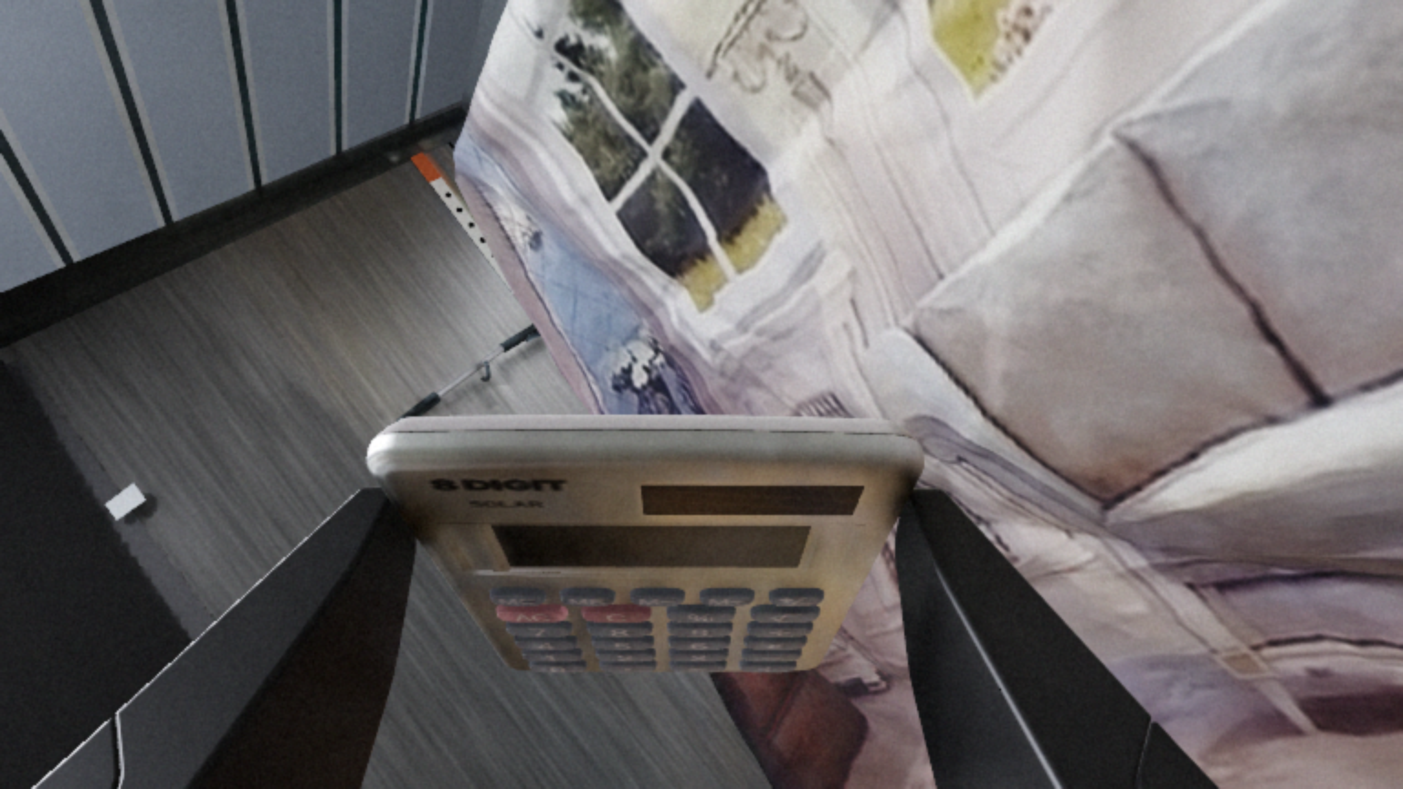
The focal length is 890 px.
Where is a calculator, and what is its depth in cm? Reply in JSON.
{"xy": [572, 541], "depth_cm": 10.7}
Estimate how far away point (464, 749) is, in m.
1.808
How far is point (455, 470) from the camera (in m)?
0.089
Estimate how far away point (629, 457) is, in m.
0.087
